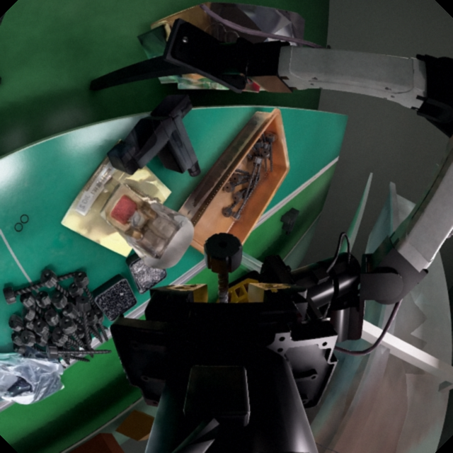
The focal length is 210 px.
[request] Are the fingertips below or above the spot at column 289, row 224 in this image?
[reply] Below.
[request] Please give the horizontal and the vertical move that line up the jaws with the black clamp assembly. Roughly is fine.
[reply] Left 0.11 meters; up 0.15 meters.
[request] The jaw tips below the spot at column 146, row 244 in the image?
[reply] Yes.
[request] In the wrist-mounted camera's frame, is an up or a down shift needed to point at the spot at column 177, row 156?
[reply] Up.
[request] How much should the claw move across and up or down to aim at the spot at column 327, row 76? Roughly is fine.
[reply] Right 0.13 meters; up 0.24 meters.
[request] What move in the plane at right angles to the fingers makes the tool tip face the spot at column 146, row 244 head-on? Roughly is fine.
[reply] Left 0.11 meters; up 0.02 meters.
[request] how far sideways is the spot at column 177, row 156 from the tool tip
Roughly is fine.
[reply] Left 0.08 meters.
